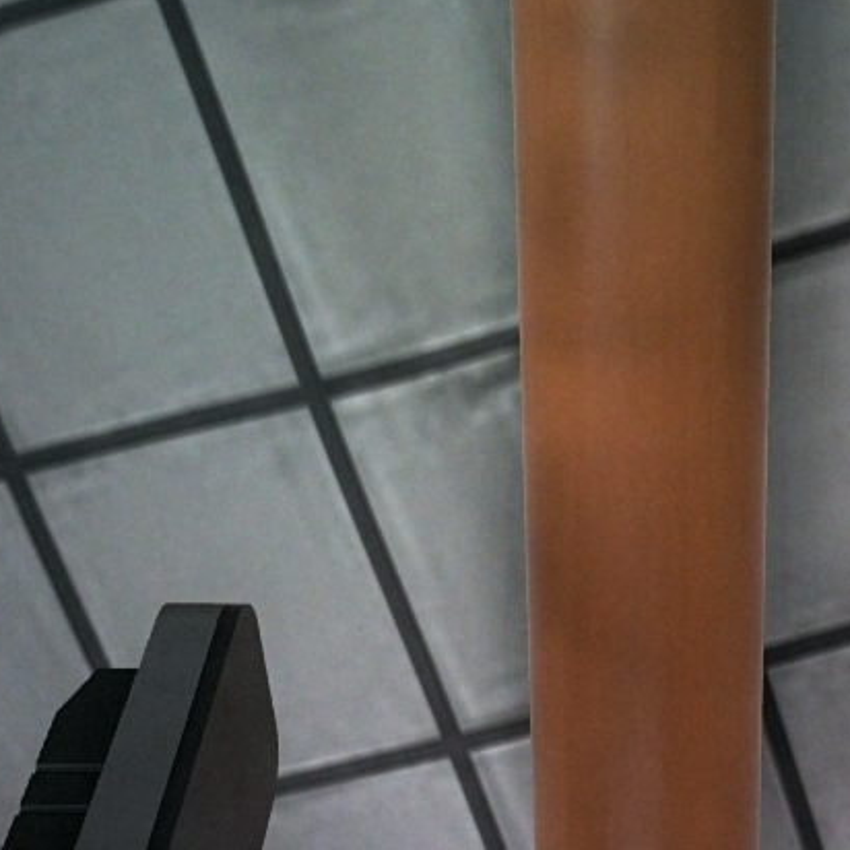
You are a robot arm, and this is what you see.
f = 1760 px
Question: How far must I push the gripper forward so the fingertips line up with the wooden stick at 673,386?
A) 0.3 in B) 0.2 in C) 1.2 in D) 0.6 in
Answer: C) 1.2 in

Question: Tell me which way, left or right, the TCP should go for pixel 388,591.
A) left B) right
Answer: A) left

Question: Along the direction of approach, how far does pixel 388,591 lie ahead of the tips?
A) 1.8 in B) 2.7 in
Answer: A) 1.8 in

